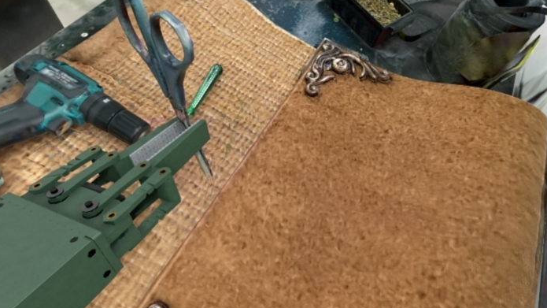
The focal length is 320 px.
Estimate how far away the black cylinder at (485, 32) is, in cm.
59.5
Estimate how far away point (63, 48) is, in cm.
54.2
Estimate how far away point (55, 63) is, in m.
0.44
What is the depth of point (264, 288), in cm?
39.1
